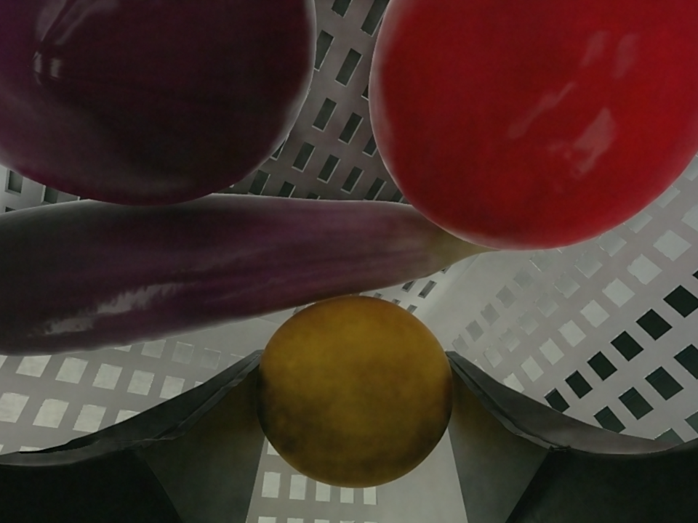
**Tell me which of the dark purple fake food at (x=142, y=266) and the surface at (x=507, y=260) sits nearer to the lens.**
the dark purple fake food at (x=142, y=266)

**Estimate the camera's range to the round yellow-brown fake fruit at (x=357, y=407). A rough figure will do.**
10 centimeters from the camera.

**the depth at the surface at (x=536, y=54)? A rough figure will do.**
Around 6 centimeters.

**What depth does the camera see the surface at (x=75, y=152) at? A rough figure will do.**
Maybe 7 centimeters.

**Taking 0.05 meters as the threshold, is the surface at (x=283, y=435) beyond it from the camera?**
yes

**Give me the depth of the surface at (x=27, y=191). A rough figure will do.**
13 centimeters from the camera.

